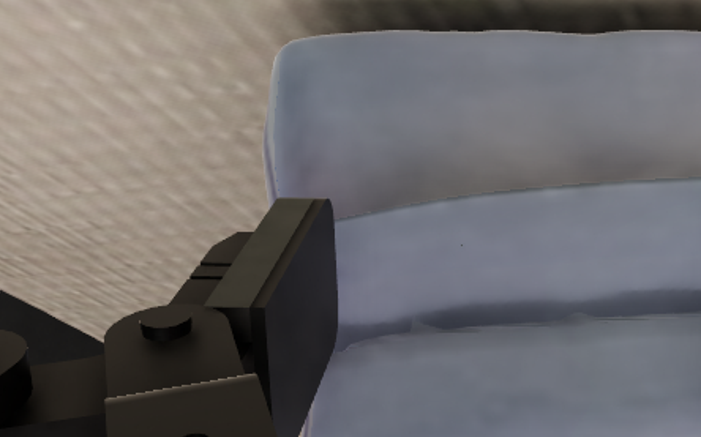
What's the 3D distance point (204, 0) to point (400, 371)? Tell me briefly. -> distance from point (204, 0) to point (400, 371) is roughly 9.5 cm
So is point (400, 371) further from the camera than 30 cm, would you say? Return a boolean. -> false
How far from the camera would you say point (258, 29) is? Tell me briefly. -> In camera coordinates, point (258, 29) has a depth of 24.5 cm.
